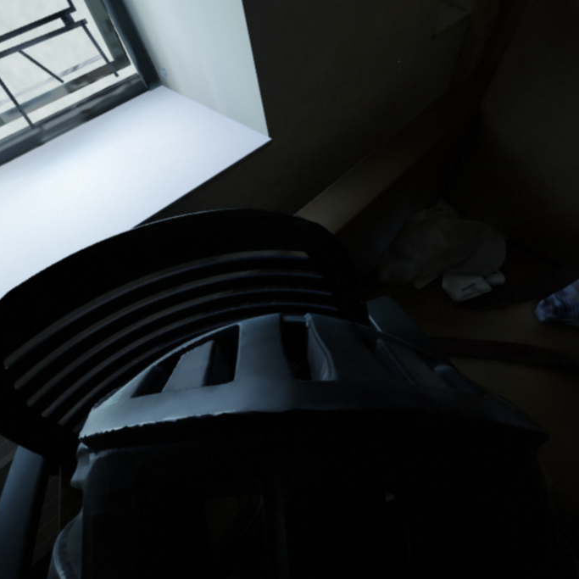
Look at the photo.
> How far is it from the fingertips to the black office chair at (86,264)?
About 32.6 centimeters.
